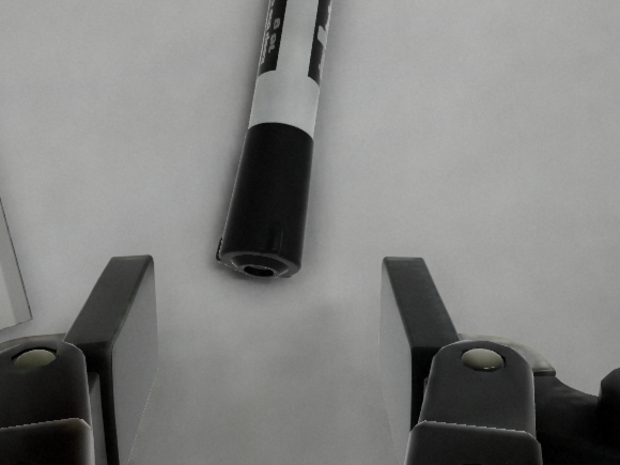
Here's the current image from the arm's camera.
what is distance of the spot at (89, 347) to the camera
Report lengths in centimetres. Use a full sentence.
Along the camera's viewing axis, the spot at (89, 347) is 10.9 cm out.
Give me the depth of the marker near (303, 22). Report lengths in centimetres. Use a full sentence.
The distance between the camera and the marker near (303, 22) comes out to 20.4 cm.
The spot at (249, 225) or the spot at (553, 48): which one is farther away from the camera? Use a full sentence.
Comparing how far the spot at (249, 225) and the spot at (553, 48) are from the camera, the farther is the spot at (553, 48).
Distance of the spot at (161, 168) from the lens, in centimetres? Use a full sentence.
In camera coordinates, the spot at (161, 168) has a depth of 21.0 cm.
